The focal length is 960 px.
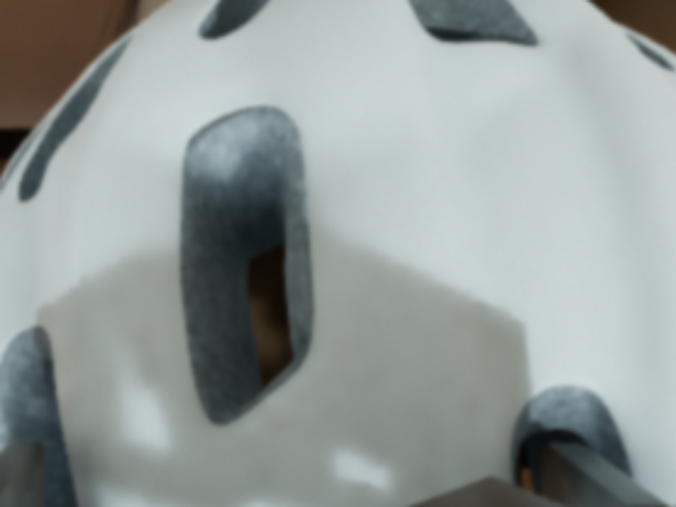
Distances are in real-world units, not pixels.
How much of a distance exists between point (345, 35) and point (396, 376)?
0.064 metres

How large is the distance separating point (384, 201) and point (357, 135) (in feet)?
0.043

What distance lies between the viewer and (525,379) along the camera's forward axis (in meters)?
0.155

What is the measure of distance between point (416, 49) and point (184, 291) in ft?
0.197

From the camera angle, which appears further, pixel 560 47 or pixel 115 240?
pixel 560 47

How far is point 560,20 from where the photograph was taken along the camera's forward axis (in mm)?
191

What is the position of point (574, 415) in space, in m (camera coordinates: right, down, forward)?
(0.038, 0.026, 0.161)

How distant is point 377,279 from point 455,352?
16 mm

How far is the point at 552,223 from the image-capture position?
0.534 feet

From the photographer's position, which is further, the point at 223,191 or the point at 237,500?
the point at 223,191

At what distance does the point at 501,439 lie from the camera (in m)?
0.151

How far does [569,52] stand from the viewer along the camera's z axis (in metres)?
0.185

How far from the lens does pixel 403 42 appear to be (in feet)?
0.561

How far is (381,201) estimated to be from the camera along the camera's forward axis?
6.03 inches

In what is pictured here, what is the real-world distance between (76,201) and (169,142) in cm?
1.9

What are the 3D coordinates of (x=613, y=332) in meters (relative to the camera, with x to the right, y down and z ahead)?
(0.045, 0.013, 0.161)

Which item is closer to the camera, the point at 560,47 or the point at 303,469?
the point at 303,469

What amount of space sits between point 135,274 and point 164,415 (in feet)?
0.077

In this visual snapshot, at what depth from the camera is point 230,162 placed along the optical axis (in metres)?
0.169

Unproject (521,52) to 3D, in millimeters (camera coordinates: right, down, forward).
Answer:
(34, -37, 182)

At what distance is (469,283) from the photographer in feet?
0.503
